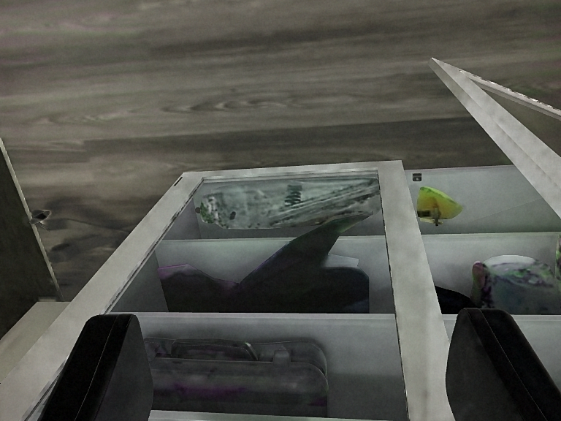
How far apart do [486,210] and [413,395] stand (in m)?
0.803

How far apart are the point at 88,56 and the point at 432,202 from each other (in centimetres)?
106.8

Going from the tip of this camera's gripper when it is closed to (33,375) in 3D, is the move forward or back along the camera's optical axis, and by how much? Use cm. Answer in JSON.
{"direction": "forward", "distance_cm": 54.2}

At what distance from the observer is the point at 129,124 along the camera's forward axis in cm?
141.3

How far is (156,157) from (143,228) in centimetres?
50.4

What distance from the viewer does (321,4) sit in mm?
1182

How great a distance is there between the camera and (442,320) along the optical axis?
0.642 metres

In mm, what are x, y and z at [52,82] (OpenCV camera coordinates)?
(-699, -392, 1386)

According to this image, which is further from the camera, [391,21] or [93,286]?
[391,21]

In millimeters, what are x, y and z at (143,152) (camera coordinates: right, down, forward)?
(-439, -186, 1450)

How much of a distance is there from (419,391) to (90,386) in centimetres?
54.6

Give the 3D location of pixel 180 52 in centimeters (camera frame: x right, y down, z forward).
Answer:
(-28.6, -44.9, 129.1)

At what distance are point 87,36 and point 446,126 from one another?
1.060m

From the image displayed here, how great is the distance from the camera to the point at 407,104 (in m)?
1.267

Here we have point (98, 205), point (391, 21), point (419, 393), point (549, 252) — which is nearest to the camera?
point (419, 393)

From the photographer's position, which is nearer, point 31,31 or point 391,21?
point 391,21

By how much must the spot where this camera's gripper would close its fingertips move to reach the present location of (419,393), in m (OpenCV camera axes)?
(0.161, 0.192, 0.448)

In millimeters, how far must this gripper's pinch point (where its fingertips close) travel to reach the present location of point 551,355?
797

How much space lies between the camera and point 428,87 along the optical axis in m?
1.238

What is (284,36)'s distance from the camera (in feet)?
4.037

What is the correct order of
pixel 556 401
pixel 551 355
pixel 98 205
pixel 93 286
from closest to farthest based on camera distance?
pixel 556 401 → pixel 551 355 → pixel 93 286 → pixel 98 205

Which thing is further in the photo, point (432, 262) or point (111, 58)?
point (111, 58)

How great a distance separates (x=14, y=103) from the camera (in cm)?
143.6

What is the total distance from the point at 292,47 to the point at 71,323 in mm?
891

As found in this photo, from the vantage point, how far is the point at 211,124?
54.14 inches

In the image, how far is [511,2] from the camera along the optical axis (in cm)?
112.0

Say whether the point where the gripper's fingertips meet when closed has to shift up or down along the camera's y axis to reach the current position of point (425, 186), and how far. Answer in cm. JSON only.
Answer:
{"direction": "up", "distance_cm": 8.9}
